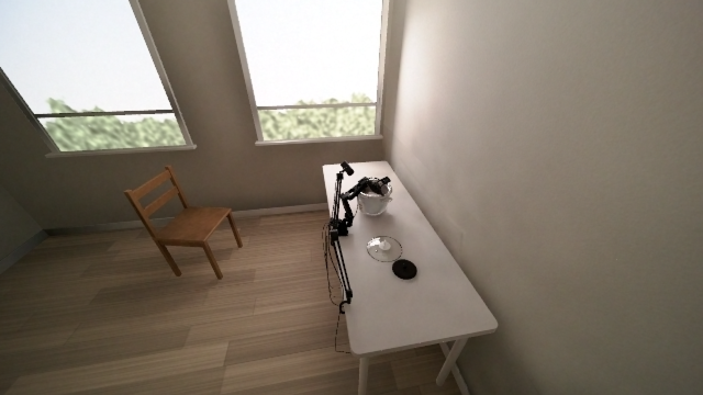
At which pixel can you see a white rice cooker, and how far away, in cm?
[368, 209], 148.3 cm

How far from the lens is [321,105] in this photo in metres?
2.179

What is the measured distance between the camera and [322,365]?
1480mm

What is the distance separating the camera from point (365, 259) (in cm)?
124.7

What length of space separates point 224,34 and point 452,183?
77.59 inches

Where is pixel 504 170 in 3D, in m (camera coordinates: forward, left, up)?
(0.923, -0.597, 0.105)

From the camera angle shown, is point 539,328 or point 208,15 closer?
point 539,328

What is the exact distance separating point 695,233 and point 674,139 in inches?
7.46

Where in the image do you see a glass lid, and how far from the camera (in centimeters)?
(391, 248), 128.9 centimeters

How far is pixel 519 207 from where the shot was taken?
873 millimetres

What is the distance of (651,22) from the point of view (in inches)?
19.68

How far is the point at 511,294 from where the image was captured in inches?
37.27

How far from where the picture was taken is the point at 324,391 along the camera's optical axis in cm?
137.4

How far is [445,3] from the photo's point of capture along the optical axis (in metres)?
1.201

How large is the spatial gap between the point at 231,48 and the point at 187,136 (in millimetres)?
859

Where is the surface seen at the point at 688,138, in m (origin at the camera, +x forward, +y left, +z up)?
(0.466, -0.662, 0.116)

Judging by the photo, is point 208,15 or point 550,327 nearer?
point 550,327

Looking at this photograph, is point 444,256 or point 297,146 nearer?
point 444,256

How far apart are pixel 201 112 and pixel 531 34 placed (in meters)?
2.294
